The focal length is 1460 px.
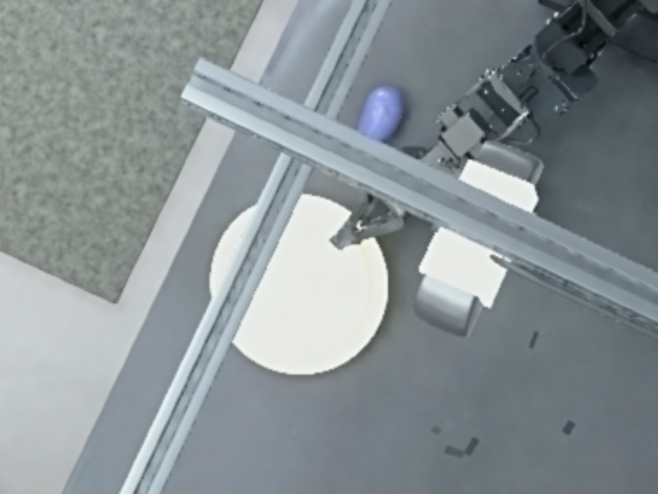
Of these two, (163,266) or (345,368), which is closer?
(345,368)

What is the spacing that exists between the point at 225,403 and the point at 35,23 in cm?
95.9

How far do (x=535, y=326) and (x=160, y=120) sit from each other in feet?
2.959

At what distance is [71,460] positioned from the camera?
2175 mm

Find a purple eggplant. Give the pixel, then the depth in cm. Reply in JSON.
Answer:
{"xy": [380, 108], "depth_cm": 146.2}

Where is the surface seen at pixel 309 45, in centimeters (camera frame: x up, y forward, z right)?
(20.8, 149.9, -2.1)

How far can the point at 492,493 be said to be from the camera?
148.0 cm

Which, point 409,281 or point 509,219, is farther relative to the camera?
point 409,281

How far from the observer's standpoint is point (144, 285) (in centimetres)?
220.3

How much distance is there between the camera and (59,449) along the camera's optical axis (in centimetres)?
217.4

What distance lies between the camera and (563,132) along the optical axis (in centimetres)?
151.5

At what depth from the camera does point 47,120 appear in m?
2.202

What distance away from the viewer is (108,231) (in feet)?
7.209

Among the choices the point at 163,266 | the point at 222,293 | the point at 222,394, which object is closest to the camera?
the point at 222,293

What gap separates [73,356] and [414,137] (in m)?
0.874

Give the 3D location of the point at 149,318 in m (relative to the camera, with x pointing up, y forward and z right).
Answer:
(-0.071, 1.465, -0.179)

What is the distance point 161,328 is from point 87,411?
2.490 ft

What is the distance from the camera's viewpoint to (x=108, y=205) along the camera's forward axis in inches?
86.62
